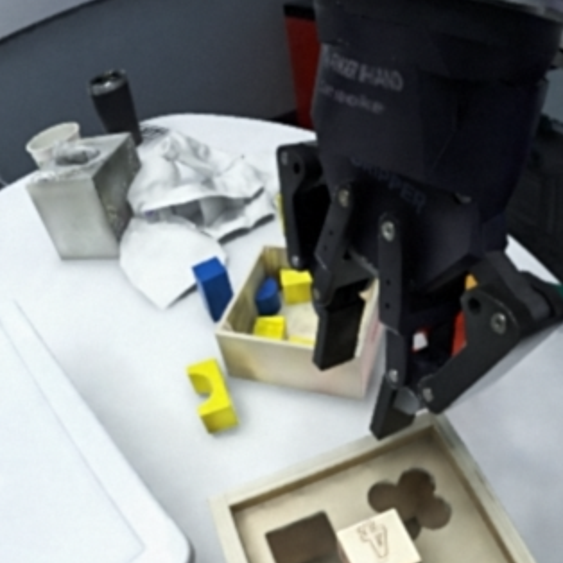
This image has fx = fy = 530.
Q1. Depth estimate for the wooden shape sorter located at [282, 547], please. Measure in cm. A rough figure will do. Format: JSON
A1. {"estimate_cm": 31}

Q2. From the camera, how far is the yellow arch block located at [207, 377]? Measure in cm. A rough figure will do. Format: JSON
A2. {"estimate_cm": 47}

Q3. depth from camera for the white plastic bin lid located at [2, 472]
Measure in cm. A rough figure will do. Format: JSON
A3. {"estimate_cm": 32}

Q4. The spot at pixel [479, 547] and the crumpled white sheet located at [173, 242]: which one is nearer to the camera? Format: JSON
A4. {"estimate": "spot at pixel [479, 547]"}

